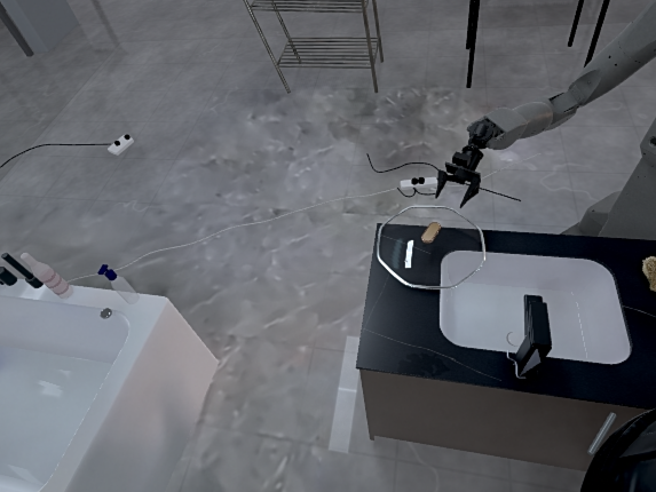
<question>Estimate the camera's range to the pale pink bottle near (x=50, y=280).</question>
<answer>1.49 metres</answer>
<question>The pale pink bottle near (x=50, y=280) to the surface at (x=585, y=243), how far?</question>
<answer>1.72 metres</answer>
<question>Depth estimate for the clear glass disc near (x=445, y=251), please.</question>
<answer>1.22 metres</answer>
<question>Measure how much further back the surface at (x=585, y=243) is relative to the surface at (x=546, y=351).</question>
<answer>0.31 metres</answer>
<question>Need the closer of the surface at (x=579, y=105) and the surface at (x=574, y=240) to the camera.</question>
<answer>the surface at (x=574, y=240)</answer>
<question>How far away does the surface at (x=584, y=101) sit from the point where this was shot?</question>
<answer>1.41 metres</answer>
<question>Work out how far the surface at (x=634, y=40) is from the camera's viewpoint.</question>
<answer>1.19 metres</answer>
<question>In this picture, how far from the camera is the surface at (x=455, y=355)?</question>
<answer>1.08 metres</answer>
